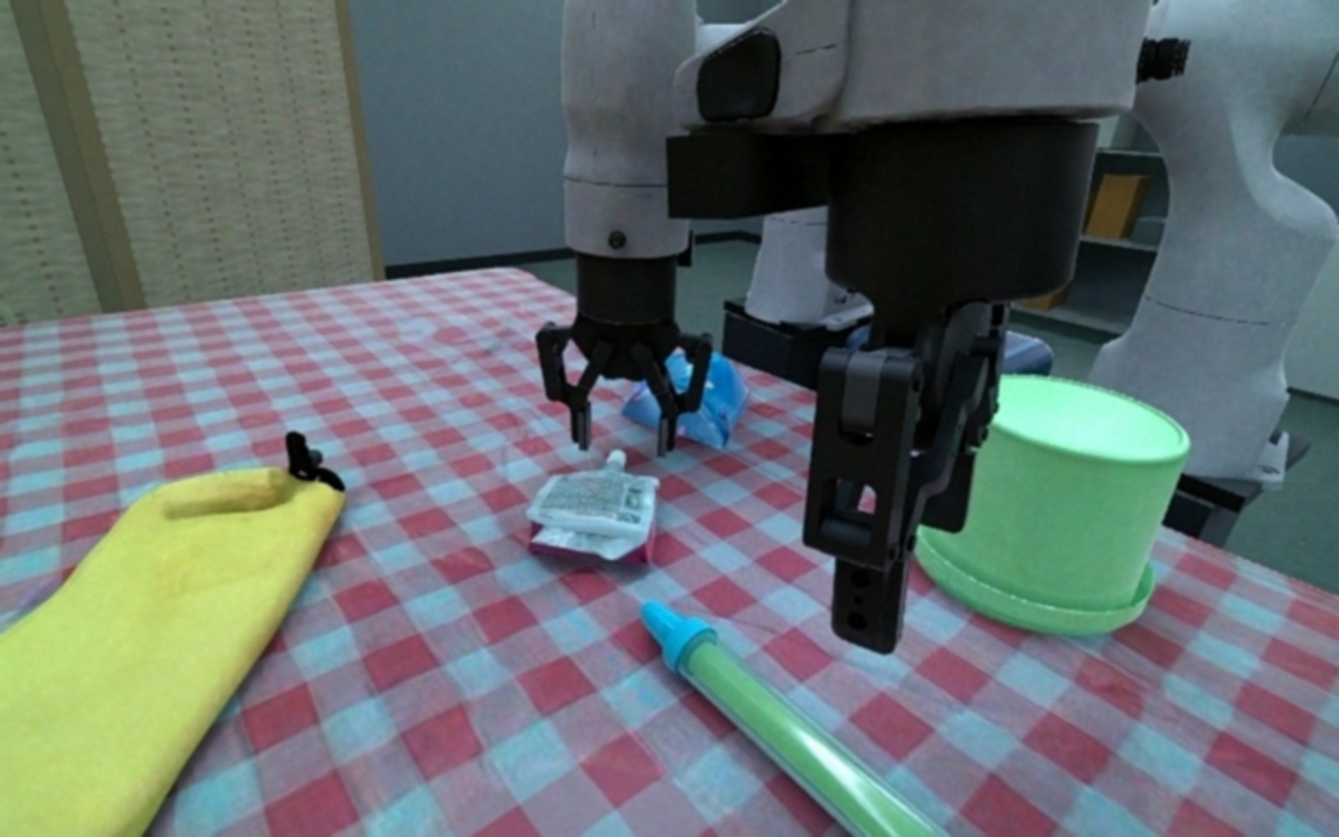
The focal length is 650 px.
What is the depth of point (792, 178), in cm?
23.1
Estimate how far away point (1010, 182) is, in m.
0.170
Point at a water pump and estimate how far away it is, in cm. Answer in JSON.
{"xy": [820, 748], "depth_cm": 28.8}
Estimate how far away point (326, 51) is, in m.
1.232
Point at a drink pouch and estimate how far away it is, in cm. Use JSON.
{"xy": [569, 513], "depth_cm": 43.9}
